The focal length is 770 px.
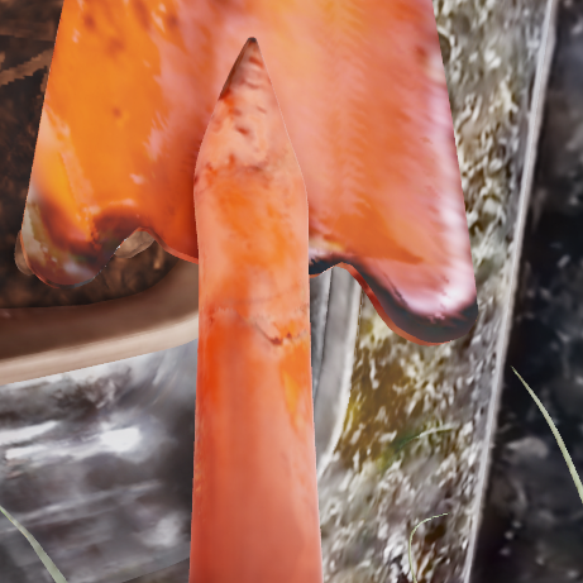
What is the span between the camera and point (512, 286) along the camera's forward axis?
0.429 meters

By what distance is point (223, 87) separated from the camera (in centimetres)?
14.5

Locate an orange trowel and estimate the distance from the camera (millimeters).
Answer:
[172,120], 137 millimeters

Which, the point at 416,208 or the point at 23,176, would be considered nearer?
the point at 416,208

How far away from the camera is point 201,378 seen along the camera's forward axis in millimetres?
118

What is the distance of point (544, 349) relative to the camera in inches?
16.42

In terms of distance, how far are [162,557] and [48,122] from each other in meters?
0.299

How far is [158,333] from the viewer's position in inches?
11.38

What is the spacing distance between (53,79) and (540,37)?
33.8 centimetres

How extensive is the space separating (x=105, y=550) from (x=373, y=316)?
171 mm

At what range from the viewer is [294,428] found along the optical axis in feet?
0.370

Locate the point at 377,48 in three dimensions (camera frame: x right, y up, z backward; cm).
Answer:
(1.8, 5.0, -15.7)

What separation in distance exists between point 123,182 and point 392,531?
336 millimetres

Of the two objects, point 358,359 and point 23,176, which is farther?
point 358,359

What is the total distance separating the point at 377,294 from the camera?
0.140 meters

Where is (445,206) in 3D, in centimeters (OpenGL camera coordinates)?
(2.9, 1.6, -14.5)

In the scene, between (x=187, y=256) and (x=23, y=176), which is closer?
(x=187, y=256)

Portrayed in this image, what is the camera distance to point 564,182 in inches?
15.72
